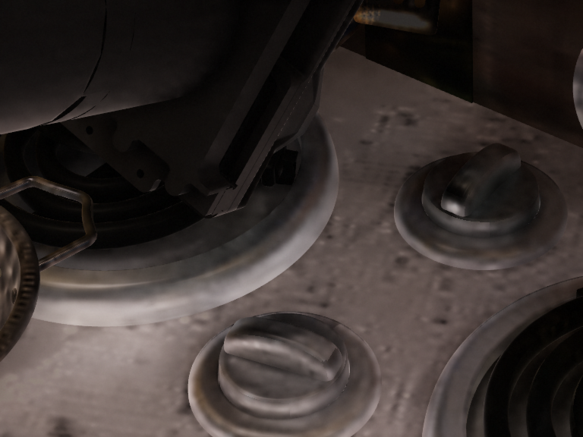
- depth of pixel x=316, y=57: 415 mm
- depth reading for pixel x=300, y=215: 487 mm
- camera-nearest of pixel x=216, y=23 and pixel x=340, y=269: pixel x=216, y=23
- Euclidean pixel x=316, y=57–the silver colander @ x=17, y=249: 94 mm
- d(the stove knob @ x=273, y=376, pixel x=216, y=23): 103 mm
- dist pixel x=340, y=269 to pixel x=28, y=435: 110 mm
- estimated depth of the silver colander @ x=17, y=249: 411 mm
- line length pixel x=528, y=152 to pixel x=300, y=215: 88 mm
